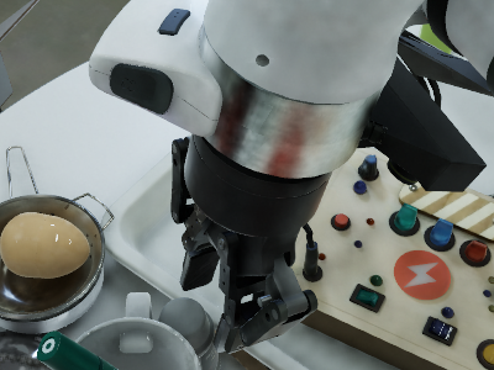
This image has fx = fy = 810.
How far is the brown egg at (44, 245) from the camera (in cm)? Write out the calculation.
Physical size ~ 6.0 cm
Edge pixels: (0, 242), (89, 249)
Size in pixels = sqrt((89 - 0)**2 + (249 - 242)**2) = 89 px
Distance from the camera = focal length * physical size / size in pixels = 810 * 6.0 / 89 = 54.6 cm
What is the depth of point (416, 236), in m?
0.597
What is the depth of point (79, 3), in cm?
182.8
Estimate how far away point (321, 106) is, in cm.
33.8
